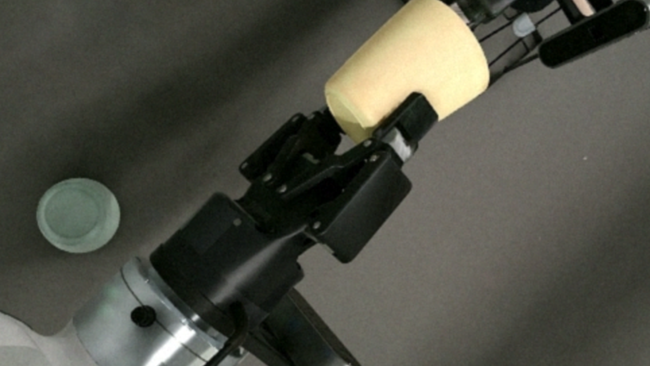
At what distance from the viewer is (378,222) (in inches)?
13.33

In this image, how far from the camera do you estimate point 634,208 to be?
0.849 meters

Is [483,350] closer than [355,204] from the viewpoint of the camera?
No

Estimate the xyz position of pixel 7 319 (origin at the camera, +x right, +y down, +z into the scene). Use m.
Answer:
(-0.152, 0.065, 0.310)

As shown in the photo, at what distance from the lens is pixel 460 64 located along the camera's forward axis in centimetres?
37.1

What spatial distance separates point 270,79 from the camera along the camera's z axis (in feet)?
2.351

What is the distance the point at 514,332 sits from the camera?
783 mm

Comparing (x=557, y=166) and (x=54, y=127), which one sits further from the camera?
(x=557, y=166)

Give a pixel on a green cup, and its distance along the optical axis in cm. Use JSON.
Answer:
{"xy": [81, 204], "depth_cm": 57.4}

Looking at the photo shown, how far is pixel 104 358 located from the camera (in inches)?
13.24

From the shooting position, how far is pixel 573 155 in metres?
0.826

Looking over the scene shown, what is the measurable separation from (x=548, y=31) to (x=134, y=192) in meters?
0.561

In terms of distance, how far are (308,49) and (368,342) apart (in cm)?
34.5

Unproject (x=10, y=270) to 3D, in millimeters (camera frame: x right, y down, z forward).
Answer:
(-306, 85, 630)

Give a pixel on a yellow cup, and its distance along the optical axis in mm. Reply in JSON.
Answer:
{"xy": [452, 53], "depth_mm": 369}

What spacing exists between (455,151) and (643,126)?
0.301 metres

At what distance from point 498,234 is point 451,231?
6.7cm

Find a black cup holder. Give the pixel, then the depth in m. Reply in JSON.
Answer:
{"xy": [522, 24], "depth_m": 0.637}

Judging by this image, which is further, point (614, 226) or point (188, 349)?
point (614, 226)

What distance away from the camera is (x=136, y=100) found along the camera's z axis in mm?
675
